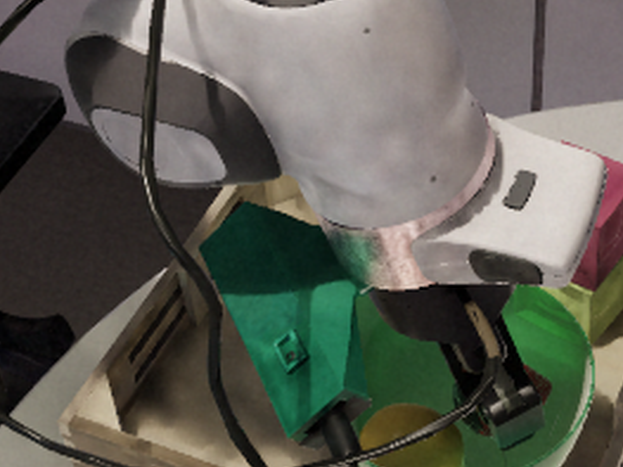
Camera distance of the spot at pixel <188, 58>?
around 59.9 centimetres
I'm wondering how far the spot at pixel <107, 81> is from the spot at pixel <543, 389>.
around 32.7 centimetres
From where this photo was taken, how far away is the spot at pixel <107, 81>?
around 61.7 centimetres
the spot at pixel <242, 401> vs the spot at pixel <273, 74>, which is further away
the spot at pixel <242, 401>
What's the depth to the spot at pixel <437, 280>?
around 65.3 centimetres
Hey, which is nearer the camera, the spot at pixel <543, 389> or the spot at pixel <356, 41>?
the spot at pixel <356, 41>
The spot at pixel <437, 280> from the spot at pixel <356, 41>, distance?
around 14.2 centimetres
